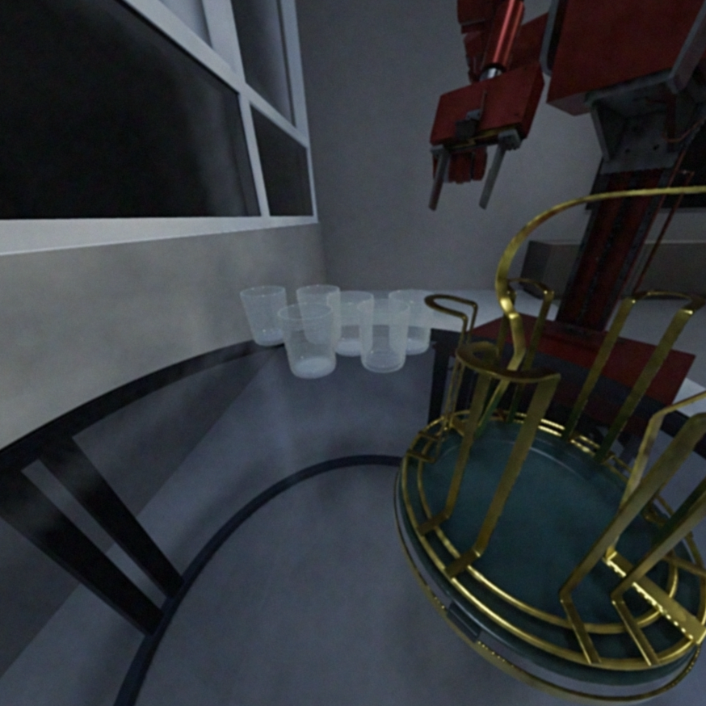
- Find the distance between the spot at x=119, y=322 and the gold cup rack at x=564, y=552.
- My estimate is 87.7 cm.
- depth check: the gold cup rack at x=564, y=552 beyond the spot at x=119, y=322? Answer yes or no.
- No
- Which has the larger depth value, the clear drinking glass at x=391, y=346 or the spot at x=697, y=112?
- The farther one is the spot at x=697, y=112.
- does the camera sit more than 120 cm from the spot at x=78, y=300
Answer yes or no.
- No
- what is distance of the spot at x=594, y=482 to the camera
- Roughly 19.9 cm.
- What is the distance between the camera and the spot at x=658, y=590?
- That's 12.0 cm.
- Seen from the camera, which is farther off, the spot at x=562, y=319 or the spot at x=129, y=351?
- The farther one is the spot at x=562, y=319.
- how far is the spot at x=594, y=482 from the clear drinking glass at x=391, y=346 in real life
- That's roughly 26.3 cm.
